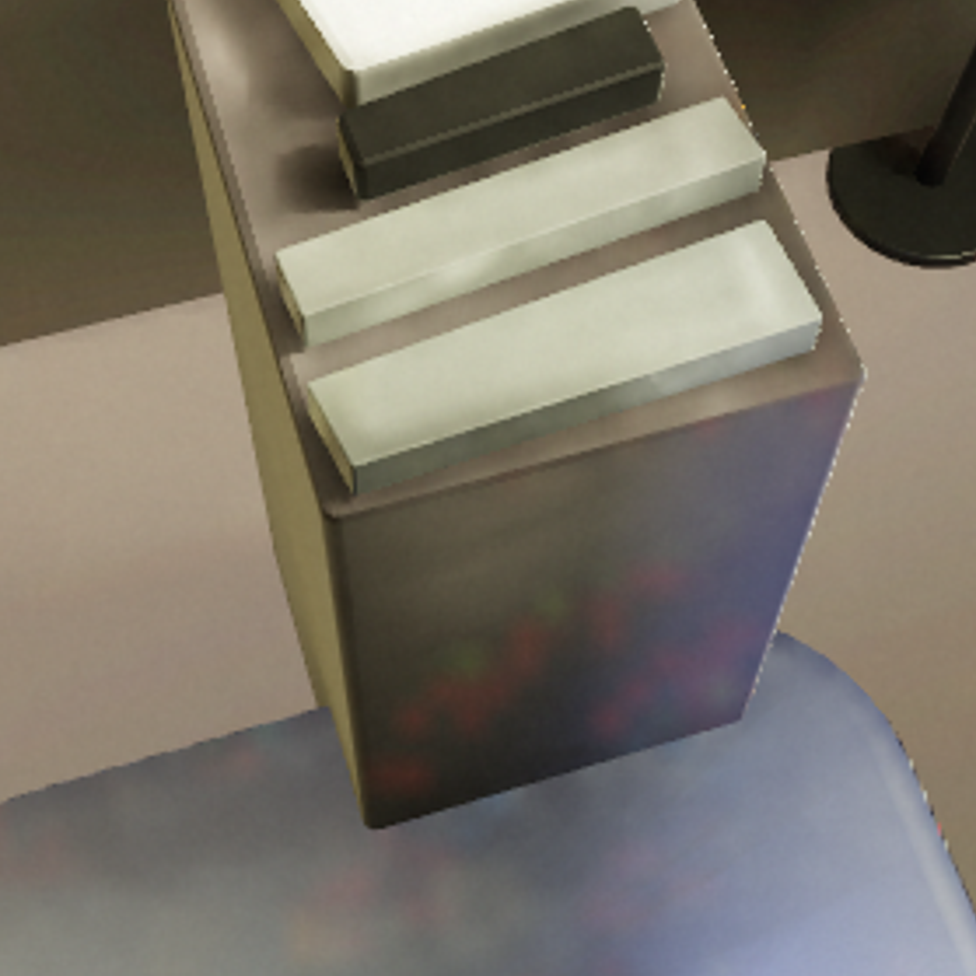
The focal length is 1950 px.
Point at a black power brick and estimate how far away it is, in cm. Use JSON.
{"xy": [411, 155], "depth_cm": 65.1}
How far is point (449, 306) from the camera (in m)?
0.65
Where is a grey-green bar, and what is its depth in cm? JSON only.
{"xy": [341, 295], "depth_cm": 62.2}
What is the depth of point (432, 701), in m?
0.77
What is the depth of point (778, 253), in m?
0.64
